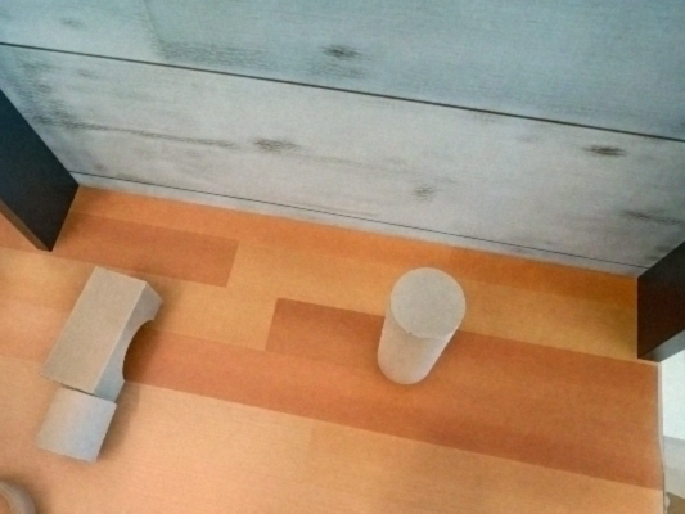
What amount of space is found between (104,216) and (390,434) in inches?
8.05

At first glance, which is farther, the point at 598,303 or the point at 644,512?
the point at 598,303

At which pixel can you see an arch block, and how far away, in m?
[120,303], 0.283 m

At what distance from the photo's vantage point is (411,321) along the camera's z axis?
0.712 feet

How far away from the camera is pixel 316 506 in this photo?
10.80 inches

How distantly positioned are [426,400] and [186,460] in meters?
0.123

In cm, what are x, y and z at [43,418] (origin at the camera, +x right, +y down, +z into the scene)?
(-15.3, 8.3, 29.0)

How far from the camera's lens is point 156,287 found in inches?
12.52

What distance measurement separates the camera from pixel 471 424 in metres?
0.289

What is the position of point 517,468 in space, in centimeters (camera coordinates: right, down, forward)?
(8.4, 10.2, 28.1)

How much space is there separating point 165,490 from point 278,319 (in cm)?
10.0

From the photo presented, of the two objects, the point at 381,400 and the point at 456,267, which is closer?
the point at 381,400

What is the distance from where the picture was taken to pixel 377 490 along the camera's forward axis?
0.277 metres

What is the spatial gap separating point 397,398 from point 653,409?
0.127 m

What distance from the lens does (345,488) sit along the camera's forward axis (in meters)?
0.277

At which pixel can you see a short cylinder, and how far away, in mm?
[82,422], 263 mm

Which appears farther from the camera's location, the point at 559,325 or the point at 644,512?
the point at 559,325

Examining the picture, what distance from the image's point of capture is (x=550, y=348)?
0.304 metres

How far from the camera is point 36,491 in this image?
27.6 cm

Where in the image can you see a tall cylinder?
(417, 350)
